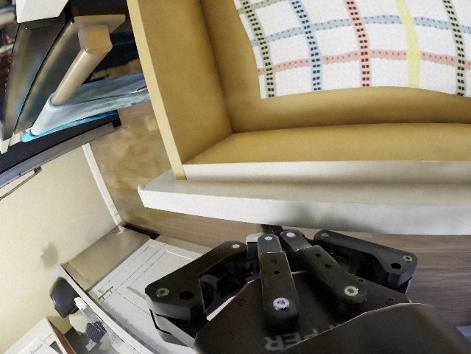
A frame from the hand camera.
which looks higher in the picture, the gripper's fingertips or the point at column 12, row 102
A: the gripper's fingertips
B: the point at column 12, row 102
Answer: B
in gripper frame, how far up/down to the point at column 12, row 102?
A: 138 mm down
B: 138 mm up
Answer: B
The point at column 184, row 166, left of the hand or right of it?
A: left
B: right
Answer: A
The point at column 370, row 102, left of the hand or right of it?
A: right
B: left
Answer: A
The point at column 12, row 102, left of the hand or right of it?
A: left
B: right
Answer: A
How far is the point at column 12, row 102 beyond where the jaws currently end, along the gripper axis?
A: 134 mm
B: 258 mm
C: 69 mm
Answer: A
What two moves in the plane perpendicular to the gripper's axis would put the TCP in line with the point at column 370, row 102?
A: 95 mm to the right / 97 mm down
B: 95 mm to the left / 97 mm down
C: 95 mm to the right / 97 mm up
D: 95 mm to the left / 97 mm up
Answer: C
